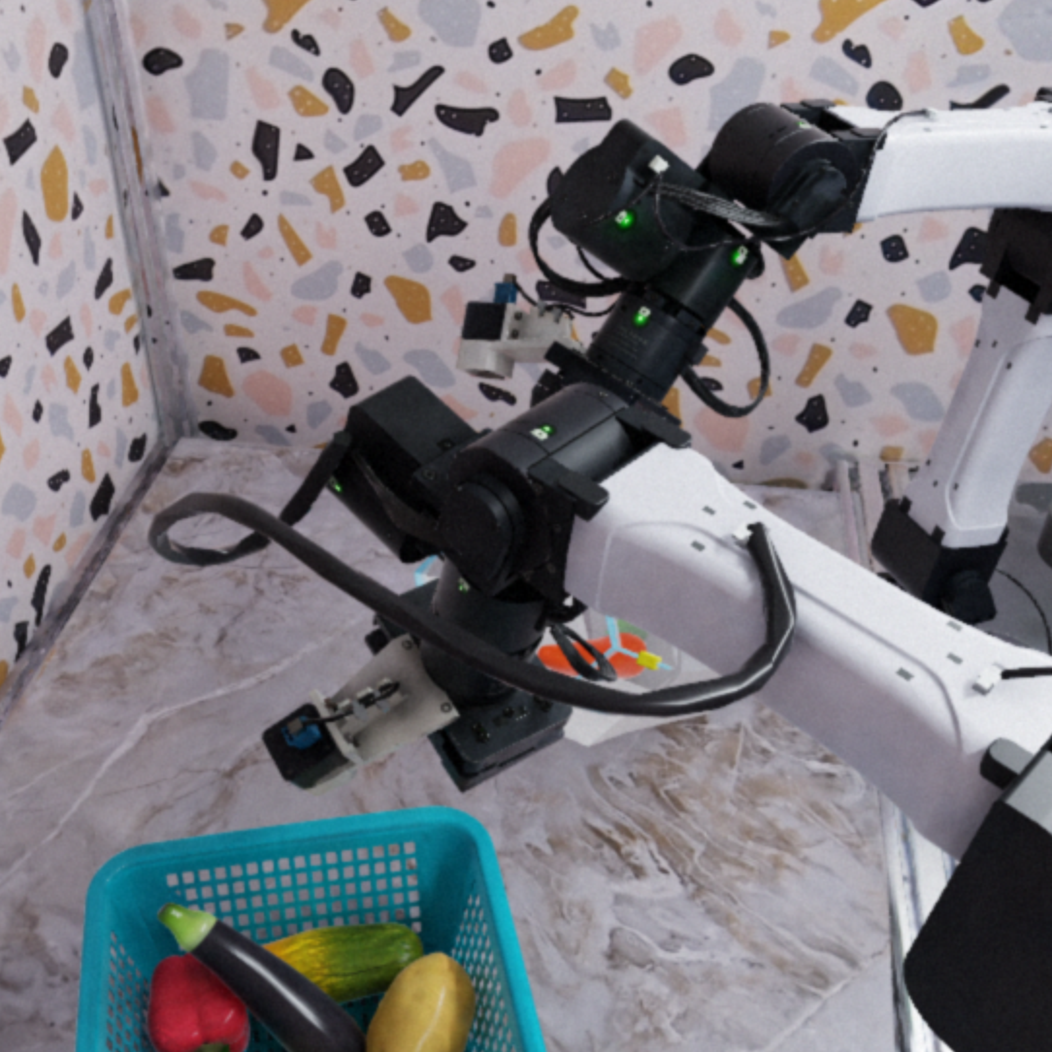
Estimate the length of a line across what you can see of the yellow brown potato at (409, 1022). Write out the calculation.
Physical size ≈ 5.9 cm
Endpoints: (378, 1006), (465, 1050)
Size in pixels = √((465 − 378)² + (1050 − 1006)²) = 97 px
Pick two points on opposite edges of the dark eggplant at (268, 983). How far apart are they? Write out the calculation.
Physical size ≈ 3.5 cm
Endpoints: (246, 1007), (288, 964)
Size in pixels = √((288 − 246)² + (1007 − 964)²) = 60 px
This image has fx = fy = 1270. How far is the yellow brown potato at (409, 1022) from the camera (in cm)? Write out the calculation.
Distance from the camera = focal length × physical size / size in pixels = 1270 × 5.9 / 97 = 77.2 cm
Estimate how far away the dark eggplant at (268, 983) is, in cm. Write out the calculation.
Distance from the camera = focal length × physical size / size in pixels = 1270 × 3.5 / 60 = 74.1 cm
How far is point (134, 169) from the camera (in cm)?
128.7
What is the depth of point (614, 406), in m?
0.526
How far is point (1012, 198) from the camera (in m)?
0.783
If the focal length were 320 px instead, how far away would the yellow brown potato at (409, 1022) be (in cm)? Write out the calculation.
Distance from the camera = focal length × physical size / size in pixels = 320 × 5.9 / 97 = 19.5 cm
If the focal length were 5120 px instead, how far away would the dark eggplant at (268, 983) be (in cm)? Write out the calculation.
Distance from the camera = focal length × physical size / size in pixels = 5120 × 3.5 / 60 = 298.7 cm
